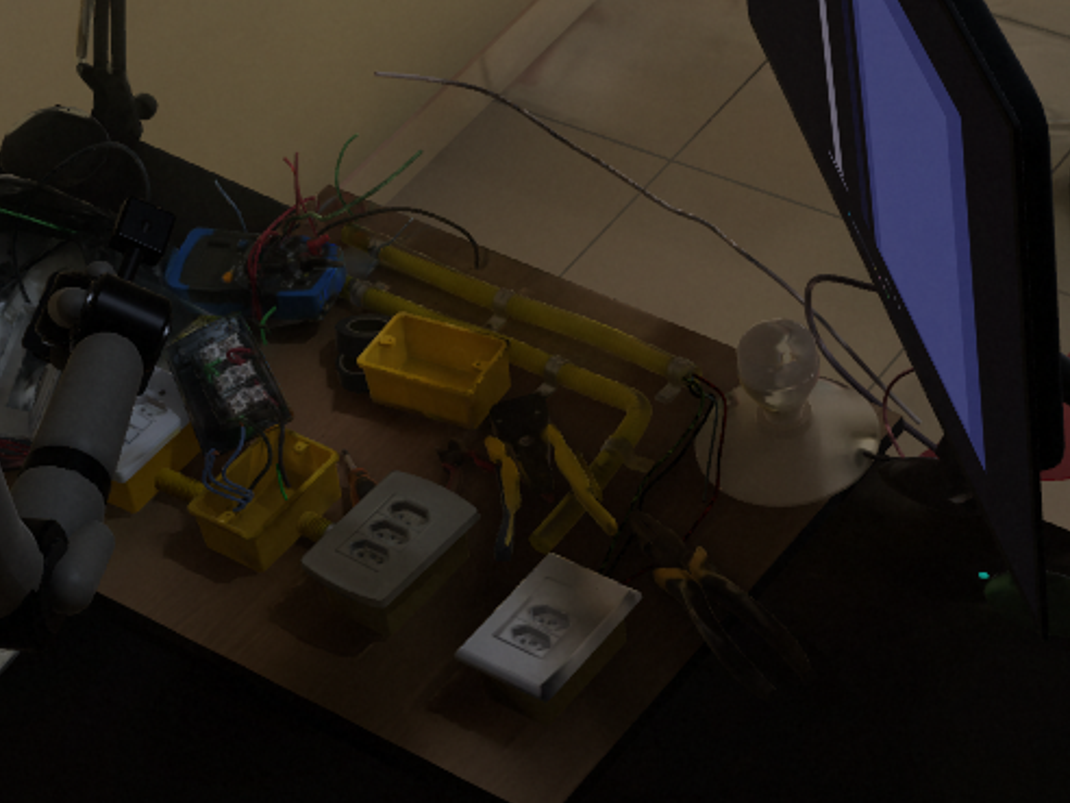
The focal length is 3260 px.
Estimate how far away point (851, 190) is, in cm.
238.9
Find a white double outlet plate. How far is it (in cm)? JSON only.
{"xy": [568, 621], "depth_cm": 234.4}
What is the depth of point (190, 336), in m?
2.571
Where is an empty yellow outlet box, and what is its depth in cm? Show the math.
Pixel: (392, 364)
Endpoints: (363, 351), (508, 389)
Apparent size = √((508 − 363)² + (389 − 351)²) = 150 px
Real size ≈ 11.9 cm
Depth = focal length × real size / apparent size = 3260 × 11.9 / 150 = 258.6 cm
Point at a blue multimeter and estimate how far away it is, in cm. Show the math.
Pixel: (320, 266)
Endpoints: (252, 275), (347, 275)
Apparent size = 347 − 252 = 95 px
Real size ≈ 8.1 cm
Depth = focal length × real size / apparent size = 3260 × 8.1 / 95 = 278.0 cm
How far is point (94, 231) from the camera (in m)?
2.654
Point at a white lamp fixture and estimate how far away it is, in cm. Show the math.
Pixel: (823, 442)
Endpoints: (796, 504), (808, 328)
Apparent size = √((808 − 796)² + (504 − 328)²) = 176 px
Real size ≈ 13.3 cm
Depth = focal length × real size / apparent size = 3260 × 13.3 / 176 = 246.4 cm
